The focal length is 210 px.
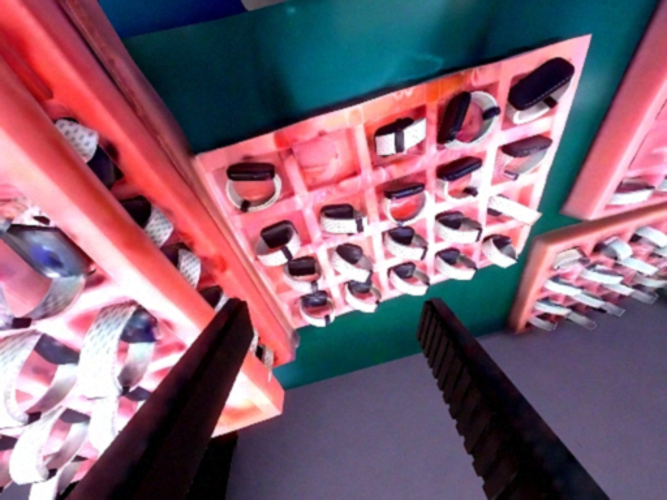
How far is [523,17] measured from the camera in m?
0.24

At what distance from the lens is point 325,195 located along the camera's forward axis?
0.904ft

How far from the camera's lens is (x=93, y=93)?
14.6 cm

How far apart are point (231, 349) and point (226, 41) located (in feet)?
0.98

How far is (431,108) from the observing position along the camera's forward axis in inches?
9.62

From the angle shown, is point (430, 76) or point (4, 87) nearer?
point (4, 87)

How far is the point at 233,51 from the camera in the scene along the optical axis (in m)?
0.22

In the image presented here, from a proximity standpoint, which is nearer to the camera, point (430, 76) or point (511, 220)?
point (430, 76)

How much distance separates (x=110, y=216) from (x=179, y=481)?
164 millimetres

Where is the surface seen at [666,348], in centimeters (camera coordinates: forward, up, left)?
(50.9, -24.1, -81.5)

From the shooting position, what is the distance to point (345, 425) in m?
0.50

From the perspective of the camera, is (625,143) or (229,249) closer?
(229,249)

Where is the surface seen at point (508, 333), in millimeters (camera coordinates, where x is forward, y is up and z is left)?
(606, -245, -511)

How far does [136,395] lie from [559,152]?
2.249ft

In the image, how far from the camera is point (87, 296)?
15.0 cm

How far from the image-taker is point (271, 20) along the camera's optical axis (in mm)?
212

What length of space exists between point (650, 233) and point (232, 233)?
2.616 feet

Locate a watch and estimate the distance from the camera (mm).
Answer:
[55, 266], 143 mm
